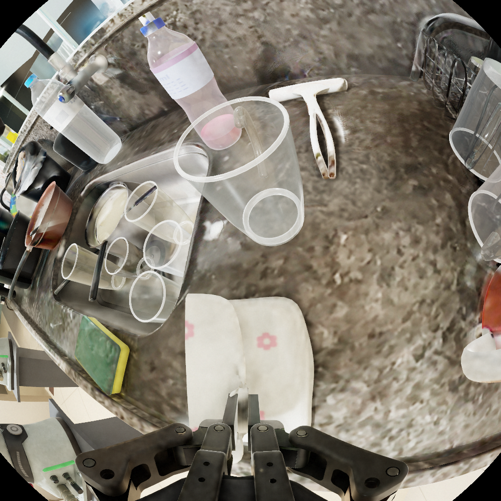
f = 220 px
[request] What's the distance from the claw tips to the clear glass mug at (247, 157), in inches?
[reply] Approximately 8.2in.
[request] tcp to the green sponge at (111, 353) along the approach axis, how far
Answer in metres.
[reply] That'd be 0.099m.
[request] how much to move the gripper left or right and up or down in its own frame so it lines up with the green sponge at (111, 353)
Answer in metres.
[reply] Move the gripper 0.172m left and 0.013m down.
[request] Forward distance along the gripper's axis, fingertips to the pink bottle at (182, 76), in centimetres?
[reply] Approximately 2.2cm.
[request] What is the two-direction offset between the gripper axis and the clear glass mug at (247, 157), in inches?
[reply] Move the gripper 0.1in right and 8.0in up.
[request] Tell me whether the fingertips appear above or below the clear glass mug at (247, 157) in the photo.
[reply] In the photo, the fingertips are below the clear glass mug at (247, 157).
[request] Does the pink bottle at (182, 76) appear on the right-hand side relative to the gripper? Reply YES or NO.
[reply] NO
